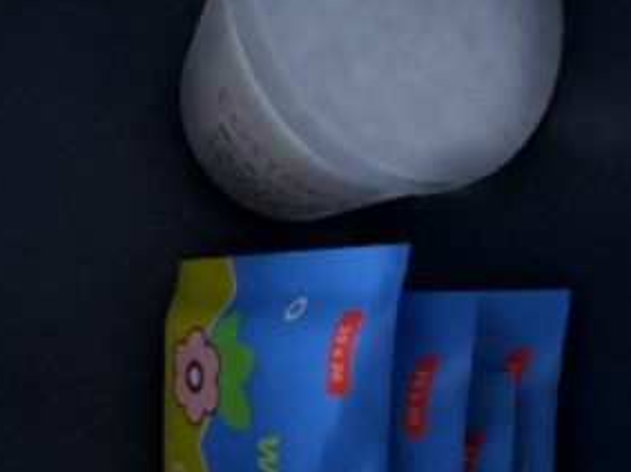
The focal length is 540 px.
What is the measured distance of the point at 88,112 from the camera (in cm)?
16.8

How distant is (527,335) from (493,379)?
0.057 ft

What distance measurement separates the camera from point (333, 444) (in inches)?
4.29

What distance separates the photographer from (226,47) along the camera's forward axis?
0.396ft

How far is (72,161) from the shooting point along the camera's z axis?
165 millimetres

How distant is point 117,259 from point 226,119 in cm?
5.8

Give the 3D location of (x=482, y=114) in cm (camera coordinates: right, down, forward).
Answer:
(3.5, -2.3, 11.8)

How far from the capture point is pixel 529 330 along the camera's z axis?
12.6cm

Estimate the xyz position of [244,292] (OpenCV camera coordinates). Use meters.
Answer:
(-0.018, 0.017, 0.146)

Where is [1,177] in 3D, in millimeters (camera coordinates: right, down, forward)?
(-84, -13, 158)

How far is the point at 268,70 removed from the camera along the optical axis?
0.10m

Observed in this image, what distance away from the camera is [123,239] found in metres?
0.17

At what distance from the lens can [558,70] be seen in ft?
0.42

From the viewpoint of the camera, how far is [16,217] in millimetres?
158
